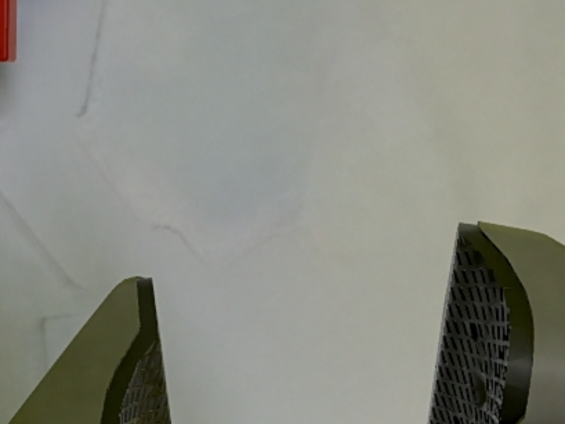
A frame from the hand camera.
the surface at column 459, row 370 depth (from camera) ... 11.0 cm
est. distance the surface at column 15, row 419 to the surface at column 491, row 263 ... 6.2 cm
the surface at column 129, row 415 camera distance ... 10.9 cm
